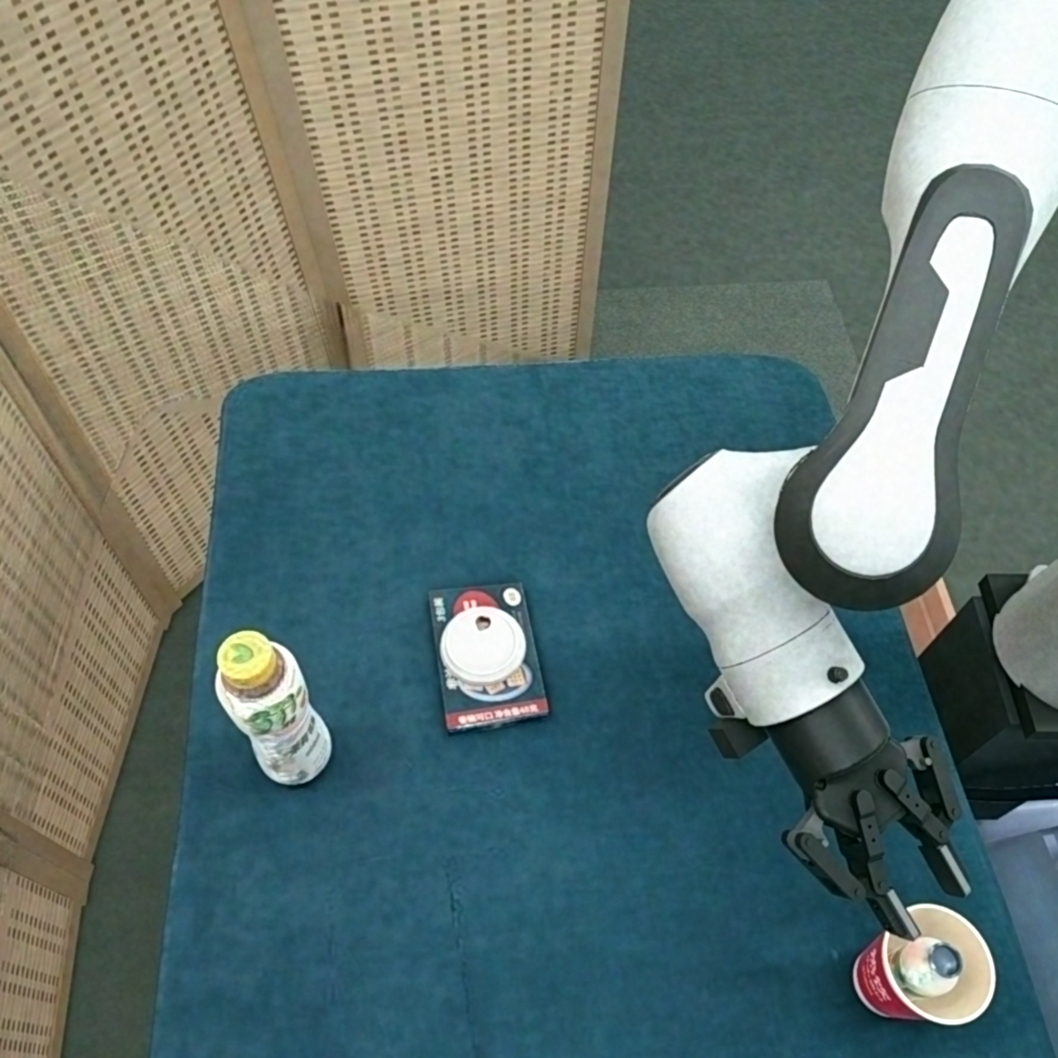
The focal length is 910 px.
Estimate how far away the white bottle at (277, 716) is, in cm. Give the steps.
Physical size ≈ 5.3 cm
Opposite edges: (246, 733), (308, 700)
Apparent size = √((308 − 246)² + (733 − 700)²) = 70 px
Depth = focal length × physical size / apparent size = 910 × 5.3 / 70 = 68.9 cm
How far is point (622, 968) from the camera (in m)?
0.76
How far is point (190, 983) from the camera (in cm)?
74.1
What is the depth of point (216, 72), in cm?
119.1
